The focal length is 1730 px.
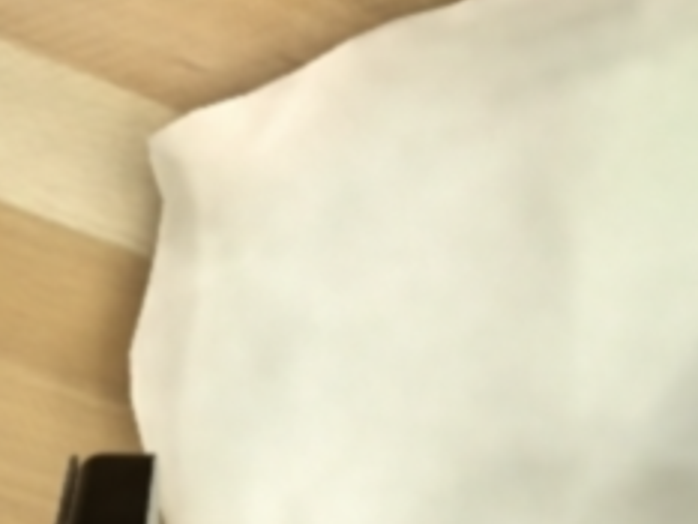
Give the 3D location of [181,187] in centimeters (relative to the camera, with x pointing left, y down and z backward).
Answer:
(2.7, -1.2, -27.5)

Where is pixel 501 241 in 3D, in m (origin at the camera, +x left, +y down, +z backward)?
(-0.024, -0.003, -0.275)

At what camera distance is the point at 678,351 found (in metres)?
0.268

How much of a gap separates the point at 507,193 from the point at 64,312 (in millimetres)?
79

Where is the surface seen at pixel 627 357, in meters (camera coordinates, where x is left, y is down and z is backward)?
(-0.043, 0.015, -0.271)

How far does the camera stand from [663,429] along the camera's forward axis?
0.270 m

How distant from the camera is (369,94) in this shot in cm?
27.0

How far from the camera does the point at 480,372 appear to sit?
279mm

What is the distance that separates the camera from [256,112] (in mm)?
267

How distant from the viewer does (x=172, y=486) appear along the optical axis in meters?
0.292

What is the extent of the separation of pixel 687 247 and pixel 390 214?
0.152ft

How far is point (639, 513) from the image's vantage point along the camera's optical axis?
27.7 centimetres

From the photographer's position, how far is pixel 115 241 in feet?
0.953

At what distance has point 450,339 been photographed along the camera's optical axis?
0.913ft
